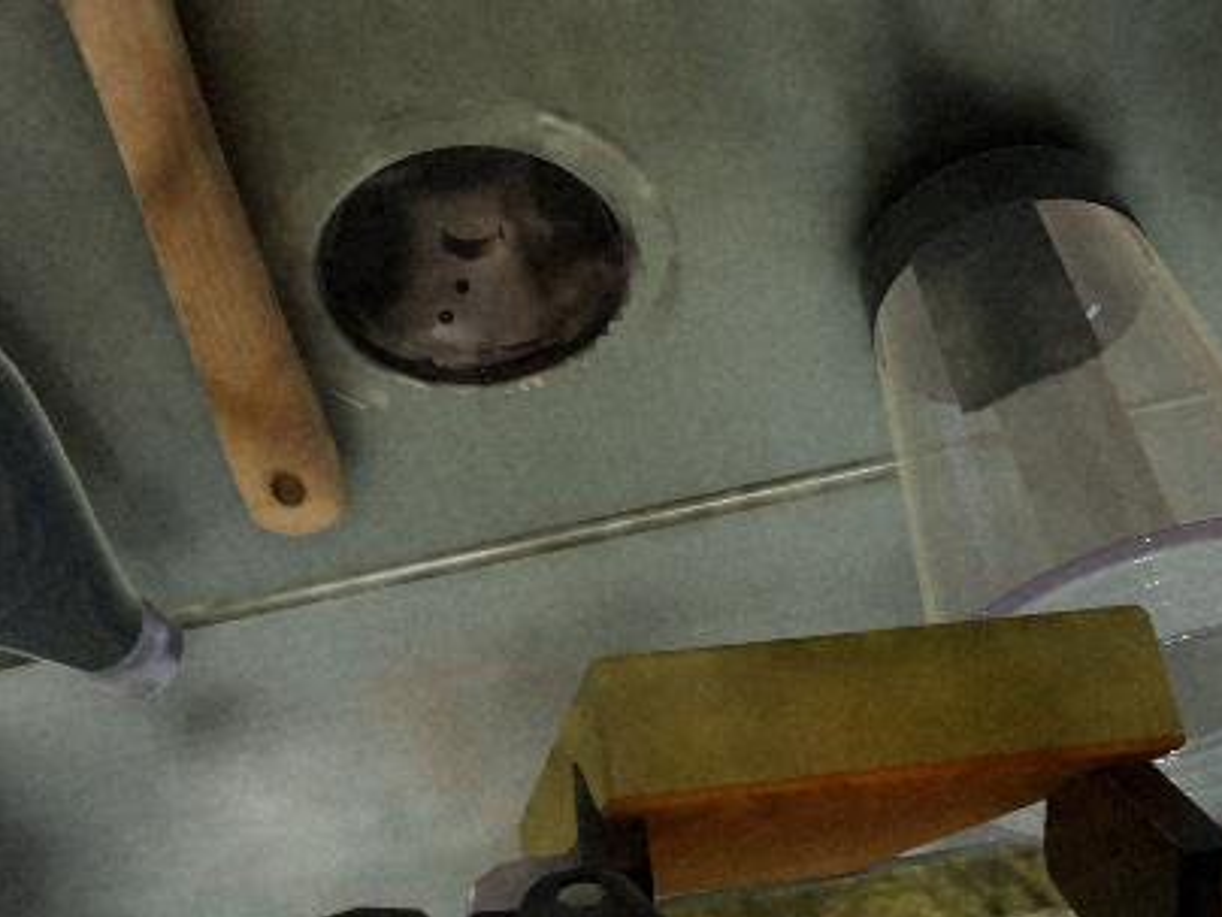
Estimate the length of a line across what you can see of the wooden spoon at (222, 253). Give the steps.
Physical size ≈ 2.4 cm
Edge pixels: (163, 275), (255, 242)
Apparent size = √((255 - 163)² + (275 - 242)²) = 98 px
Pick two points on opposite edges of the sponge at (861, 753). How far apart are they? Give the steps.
Physical size ≈ 8.4 cm
Edge pixels: (535, 786), (1179, 721)
Apparent size = √((1179 - 535)² + (786 - 721)²) = 647 px
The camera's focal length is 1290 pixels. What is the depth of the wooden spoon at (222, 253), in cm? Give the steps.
Distance from the camera = focal length × physical size / apparent size = 1290 × 2.4 / 98 = 31.6 cm
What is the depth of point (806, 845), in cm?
19.4
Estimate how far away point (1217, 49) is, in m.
0.32
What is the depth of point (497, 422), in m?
0.41
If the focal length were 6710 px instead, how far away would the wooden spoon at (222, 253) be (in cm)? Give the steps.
Distance from the camera = focal length × physical size / apparent size = 6710 × 2.4 / 98 = 164.3 cm
